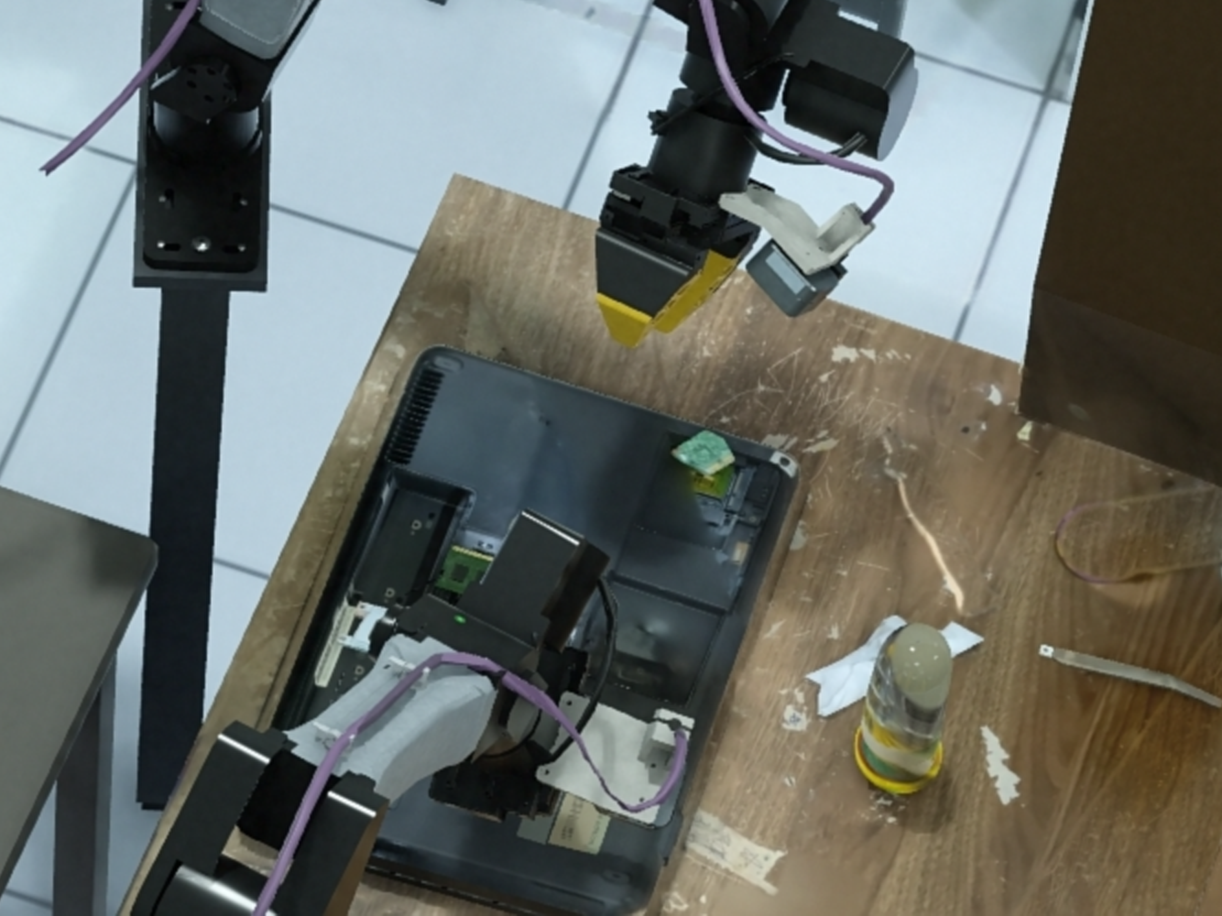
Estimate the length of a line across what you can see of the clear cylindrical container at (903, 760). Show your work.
Physical span: about 4.9 cm
Edge pixels: (855, 752), (939, 766)
Span in pixels = sqrt((939 - 855)^2 + (766 - 752)^2) = 85 px
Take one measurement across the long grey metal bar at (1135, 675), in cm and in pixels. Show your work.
Physical span: about 10.9 cm
Edge pixels: (1040, 648), (1220, 699)
Span in pixels = sqrt((1220 - 1040)^2 + (699 - 648)^2) = 187 px
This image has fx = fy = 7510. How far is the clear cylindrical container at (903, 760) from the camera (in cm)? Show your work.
Depth = focal length * physical span / span in pixels = 7510 * 4.9 / 85 = 432.9 cm
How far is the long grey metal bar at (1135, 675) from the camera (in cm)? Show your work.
Depth = focal length * physical span / span in pixels = 7510 * 10.9 / 187 = 437.7 cm
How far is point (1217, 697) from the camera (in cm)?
439.8
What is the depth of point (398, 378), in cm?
446.3
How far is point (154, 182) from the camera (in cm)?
449.5
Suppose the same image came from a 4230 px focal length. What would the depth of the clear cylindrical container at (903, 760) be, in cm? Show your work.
Depth = focal length * physical span / span in pixels = 4230 * 4.9 / 85 = 243.8 cm
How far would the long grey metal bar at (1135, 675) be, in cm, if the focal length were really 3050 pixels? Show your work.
Depth = focal length * physical span / span in pixels = 3050 * 10.9 / 187 = 177.8 cm
